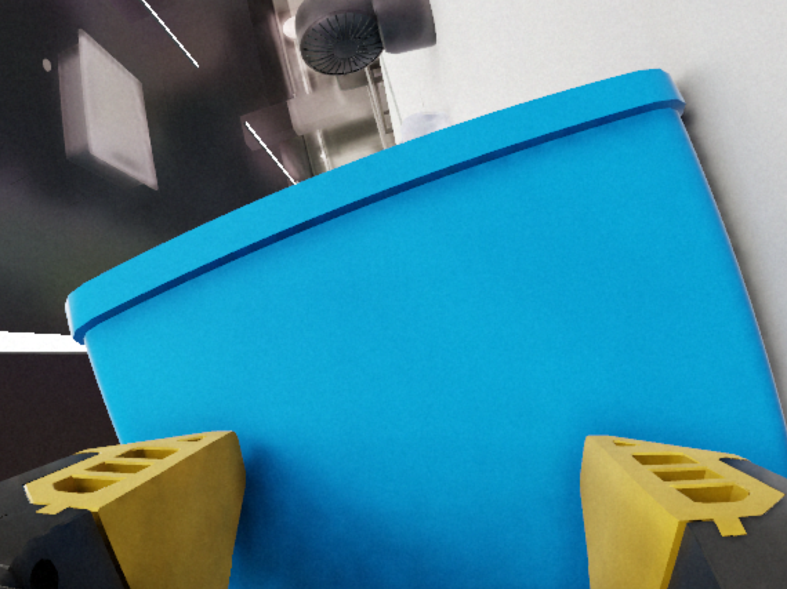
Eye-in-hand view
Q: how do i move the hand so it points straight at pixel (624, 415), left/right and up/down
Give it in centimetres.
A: right by 5.0 centimetres, up by 0.8 centimetres
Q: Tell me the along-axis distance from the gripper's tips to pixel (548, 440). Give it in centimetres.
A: 0.6 centimetres
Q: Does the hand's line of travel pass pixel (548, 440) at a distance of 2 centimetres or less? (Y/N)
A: N
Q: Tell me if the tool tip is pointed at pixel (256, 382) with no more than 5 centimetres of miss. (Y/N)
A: Y
